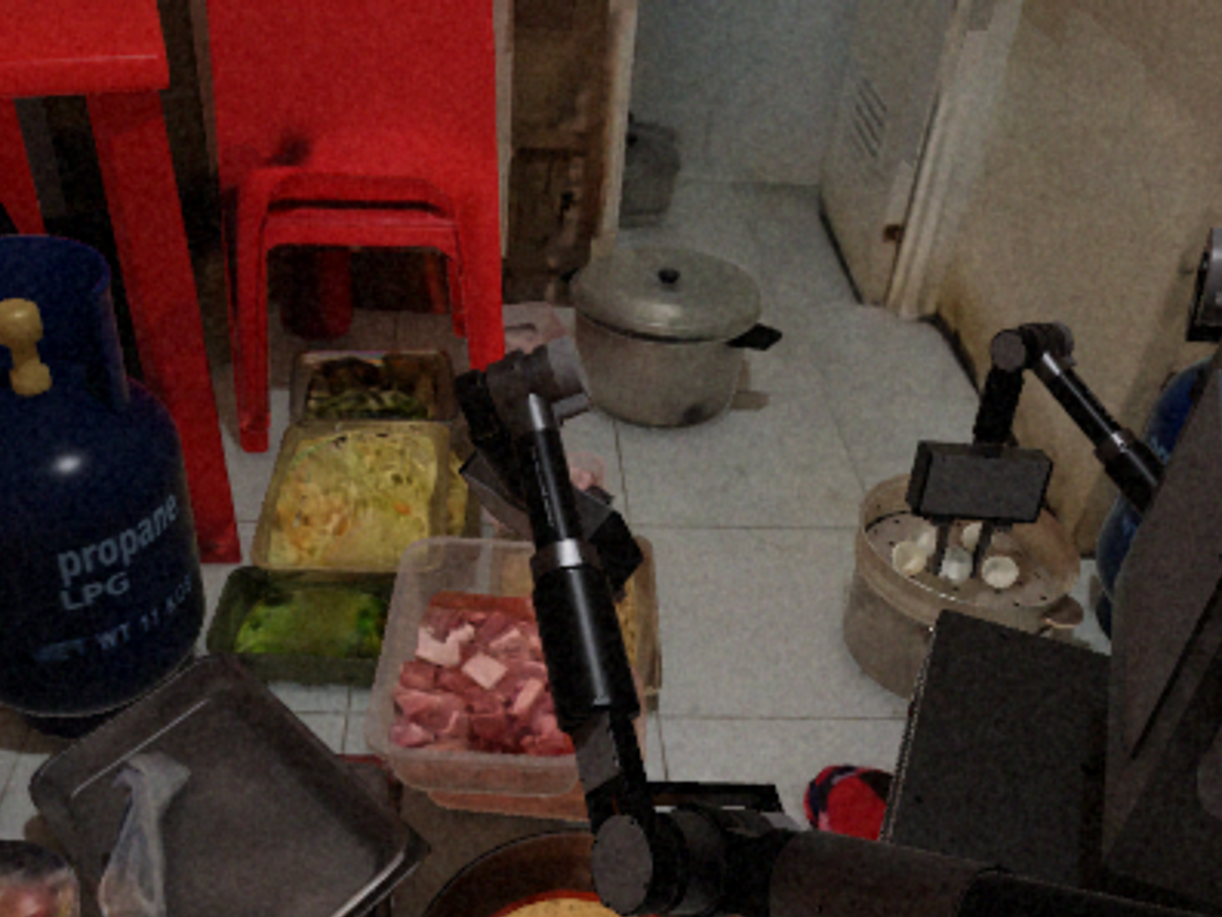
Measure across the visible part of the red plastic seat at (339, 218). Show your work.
Actual span ≈ 40.2 cm
Edges: (222, 227), (497, 207)
Span in the image = sqrt((497 - 222)^2 + (227 - 207)^2) = 276 px
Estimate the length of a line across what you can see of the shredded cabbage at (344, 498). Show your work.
Actual span ≈ 21.7 cm
Edges: (277, 498), (430, 498)
Span in the image = 430 - 277 = 153 px
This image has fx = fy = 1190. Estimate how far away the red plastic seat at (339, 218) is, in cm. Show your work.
Distance = focal length * actual span / span in the image = 1190 * 40.2 / 276 = 173.3 cm
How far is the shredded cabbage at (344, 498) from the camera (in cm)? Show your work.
Distance = focal length * actual span / span in the image = 1190 * 21.7 / 153 = 168.8 cm
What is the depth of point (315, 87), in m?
1.617
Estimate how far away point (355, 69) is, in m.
1.604
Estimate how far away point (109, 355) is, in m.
1.270
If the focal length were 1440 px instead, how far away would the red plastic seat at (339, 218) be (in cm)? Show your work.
Distance = focal length * actual span / span in the image = 1440 * 40.2 / 276 = 209.7 cm
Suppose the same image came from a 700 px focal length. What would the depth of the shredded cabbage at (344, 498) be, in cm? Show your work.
Distance = focal length * actual span / span in the image = 700 * 21.7 / 153 = 99.3 cm
